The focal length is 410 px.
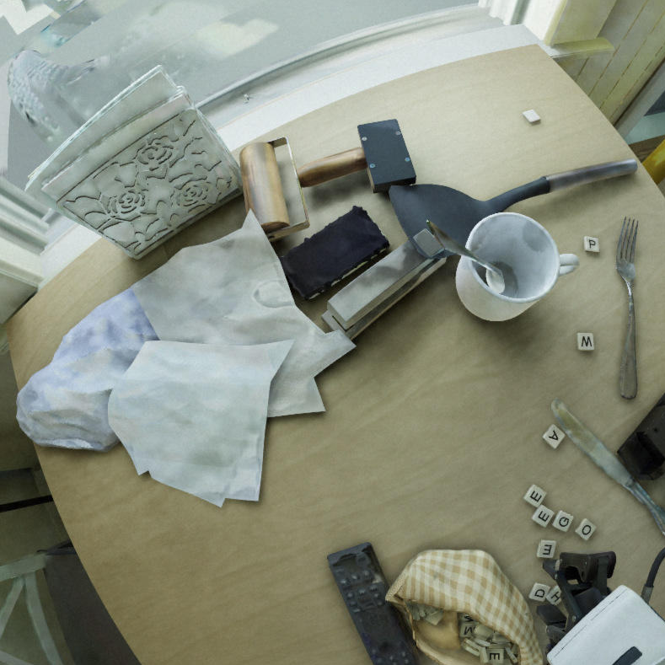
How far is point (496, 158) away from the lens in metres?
0.441

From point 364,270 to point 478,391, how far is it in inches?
6.77

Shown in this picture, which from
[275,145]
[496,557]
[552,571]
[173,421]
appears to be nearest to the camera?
[552,571]

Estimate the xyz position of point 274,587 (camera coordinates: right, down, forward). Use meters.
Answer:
(-0.070, 0.266, 0.379)

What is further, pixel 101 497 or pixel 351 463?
pixel 101 497

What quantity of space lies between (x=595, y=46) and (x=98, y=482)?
39.87 inches

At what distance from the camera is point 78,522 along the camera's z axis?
1.400 ft

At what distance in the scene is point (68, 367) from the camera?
431 mm

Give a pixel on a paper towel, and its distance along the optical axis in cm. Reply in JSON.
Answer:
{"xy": [233, 289], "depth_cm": 42.3}

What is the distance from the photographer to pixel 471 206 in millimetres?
427

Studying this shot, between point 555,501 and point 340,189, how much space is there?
1.361 feet

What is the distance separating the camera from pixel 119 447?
436 millimetres

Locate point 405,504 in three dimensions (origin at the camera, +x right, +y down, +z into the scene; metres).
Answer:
(0.070, 0.169, 0.378)

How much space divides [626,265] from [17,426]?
1.361 m

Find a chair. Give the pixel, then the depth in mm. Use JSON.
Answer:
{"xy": [109, 656], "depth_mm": 663}

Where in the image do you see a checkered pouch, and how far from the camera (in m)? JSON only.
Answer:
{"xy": [437, 584], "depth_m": 0.317}

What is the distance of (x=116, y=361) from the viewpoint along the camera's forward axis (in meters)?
0.435

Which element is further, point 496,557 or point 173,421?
point 173,421

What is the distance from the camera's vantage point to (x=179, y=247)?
473mm

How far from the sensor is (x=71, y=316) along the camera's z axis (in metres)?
0.483
